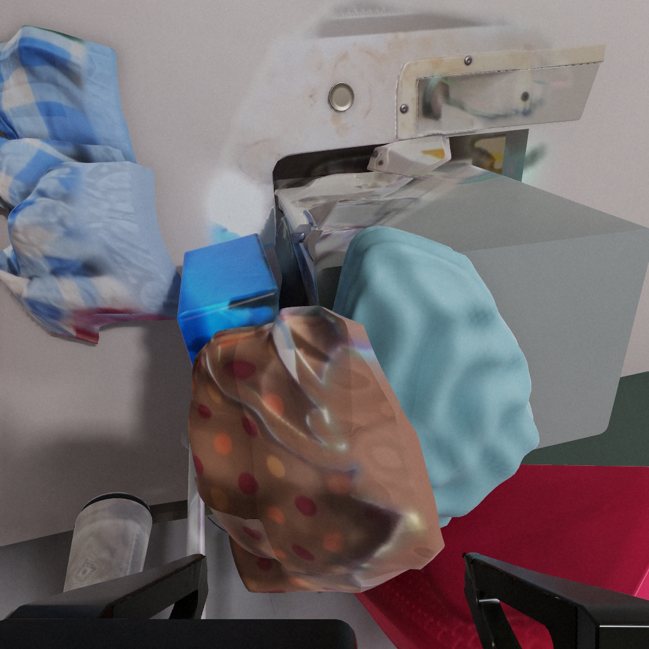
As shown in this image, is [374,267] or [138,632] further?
[374,267]

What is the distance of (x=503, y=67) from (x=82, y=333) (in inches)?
18.11

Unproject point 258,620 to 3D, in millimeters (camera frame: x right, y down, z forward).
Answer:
(-12, 54, 84)

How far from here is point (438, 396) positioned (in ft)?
0.75

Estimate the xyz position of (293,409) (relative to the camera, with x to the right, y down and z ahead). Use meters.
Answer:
(-0.013, 0.036, 0.197)

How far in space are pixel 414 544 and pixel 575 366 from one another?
0.20 metres

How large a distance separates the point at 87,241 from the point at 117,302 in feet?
0.18

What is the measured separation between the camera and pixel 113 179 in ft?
1.13

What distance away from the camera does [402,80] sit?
428 millimetres

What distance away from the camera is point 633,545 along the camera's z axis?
0.750 ft

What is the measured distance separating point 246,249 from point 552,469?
262 millimetres

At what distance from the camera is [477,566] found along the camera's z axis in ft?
0.47

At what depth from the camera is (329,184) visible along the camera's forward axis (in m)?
0.43

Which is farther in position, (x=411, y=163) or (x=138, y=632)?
(x=411, y=163)

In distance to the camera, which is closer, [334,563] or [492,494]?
[334,563]

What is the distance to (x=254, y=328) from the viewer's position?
22.8 centimetres

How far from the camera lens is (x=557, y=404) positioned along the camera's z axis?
0.34 meters
